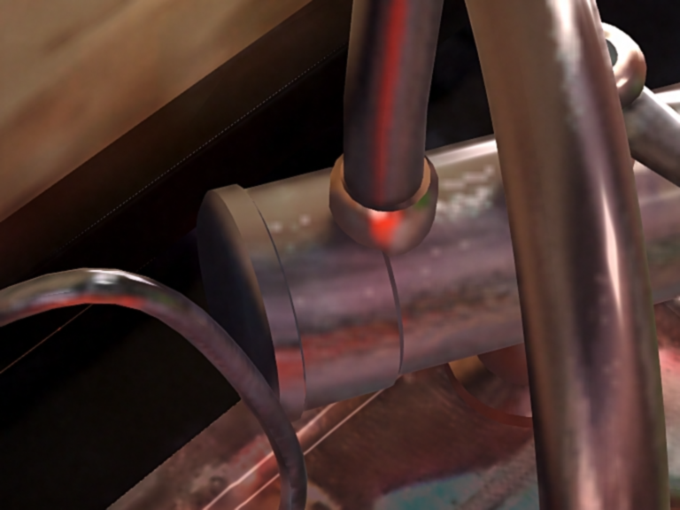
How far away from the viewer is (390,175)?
54.3 centimetres

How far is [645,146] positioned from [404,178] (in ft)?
0.20

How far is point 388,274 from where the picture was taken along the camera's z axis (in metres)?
0.56

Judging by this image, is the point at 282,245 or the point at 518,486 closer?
the point at 282,245

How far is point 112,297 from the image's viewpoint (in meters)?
0.46

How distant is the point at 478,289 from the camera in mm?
574

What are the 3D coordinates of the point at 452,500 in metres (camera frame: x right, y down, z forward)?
(0.034, 0.075, 0.646)

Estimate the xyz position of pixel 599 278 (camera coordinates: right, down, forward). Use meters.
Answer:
(0.041, 0.004, 0.337)

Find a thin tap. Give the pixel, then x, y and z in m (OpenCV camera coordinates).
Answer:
(177,316), at (-0.036, 0.014, 0.474)

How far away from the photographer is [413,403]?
0.66 metres

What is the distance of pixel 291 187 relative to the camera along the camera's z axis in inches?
22.74

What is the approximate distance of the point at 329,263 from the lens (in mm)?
561

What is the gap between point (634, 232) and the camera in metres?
0.34

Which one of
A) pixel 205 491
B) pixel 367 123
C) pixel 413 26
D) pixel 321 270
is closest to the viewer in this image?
pixel 413 26

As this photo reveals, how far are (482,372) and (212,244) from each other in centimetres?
11.4

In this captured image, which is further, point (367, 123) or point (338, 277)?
point (338, 277)

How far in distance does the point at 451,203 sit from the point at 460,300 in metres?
0.03
